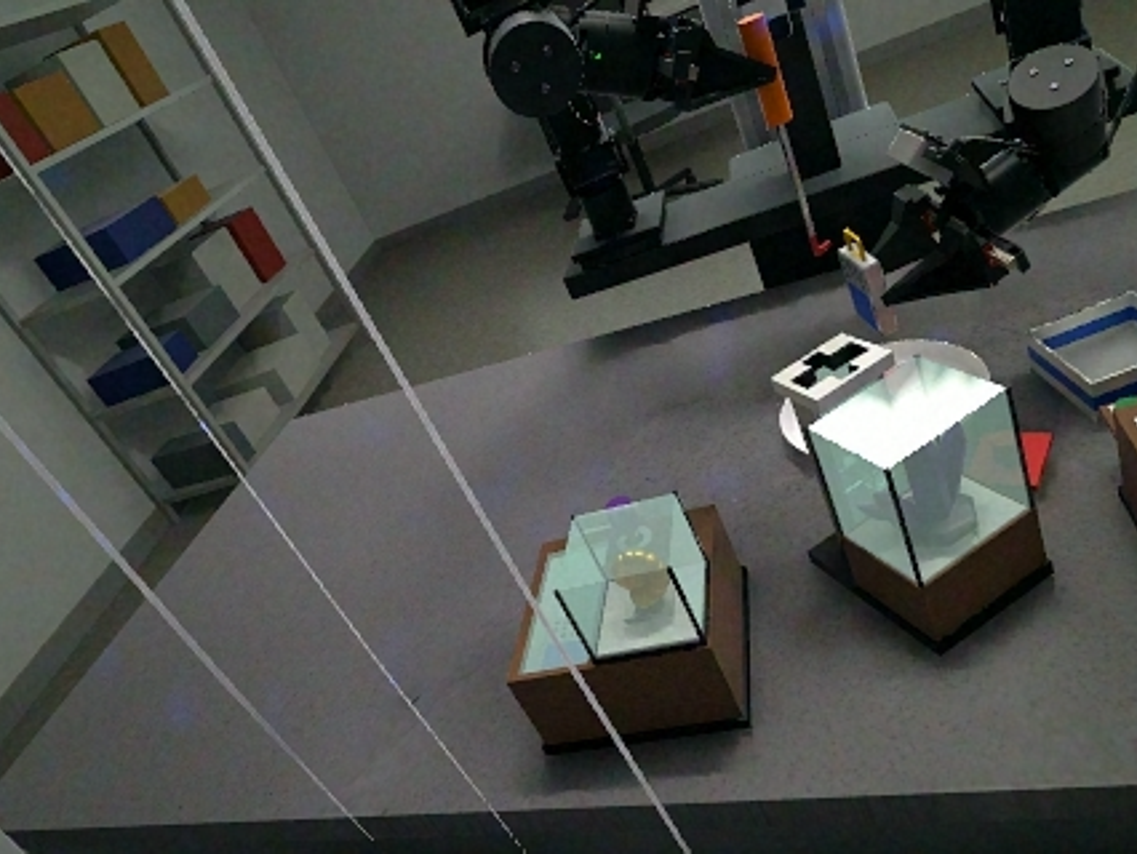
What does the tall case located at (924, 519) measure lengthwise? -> At its longest, the tall case located at (924, 519) measures roughly 8.2 in.
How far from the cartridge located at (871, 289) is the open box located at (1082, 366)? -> As the crow flies, the open box located at (1082, 366) to the cartridge located at (871, 289) is 8.2 in.
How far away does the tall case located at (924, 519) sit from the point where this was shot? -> The distance from the camera to the tall case located at (924, 519) is 22.3 in.
